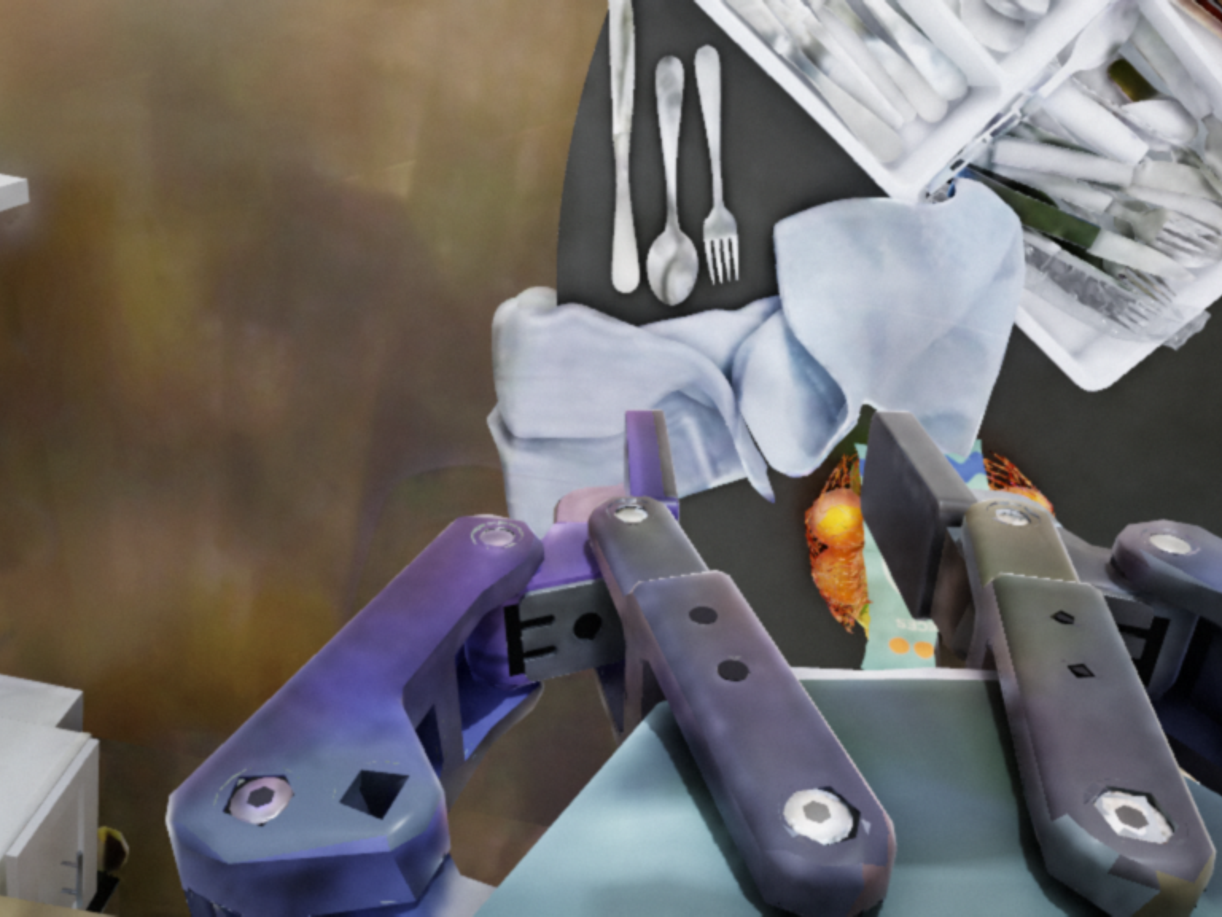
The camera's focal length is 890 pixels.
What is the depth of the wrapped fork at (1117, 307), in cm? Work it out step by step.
True span: about 12.5 cm
Opposite edges: (1024, 270), (1189, 336)
Span in pixels = sqrt((1189 - 1024)^2 + (336 - 270)^2) = 178 px
Distance from the camera = focal length * true span / span in pixels = 890 * 12.5 / 178 = 62.5 cm
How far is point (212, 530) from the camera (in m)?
1.66
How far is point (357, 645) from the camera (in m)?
0.10
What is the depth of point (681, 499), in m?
0.78
